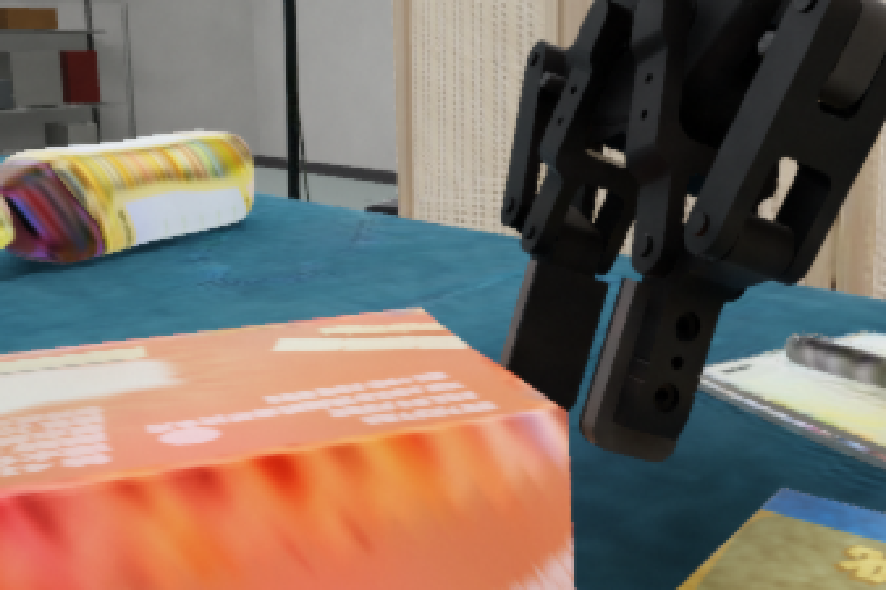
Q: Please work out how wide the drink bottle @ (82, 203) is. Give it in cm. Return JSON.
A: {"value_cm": 6.3}
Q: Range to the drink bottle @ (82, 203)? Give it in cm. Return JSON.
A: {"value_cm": 56.0}
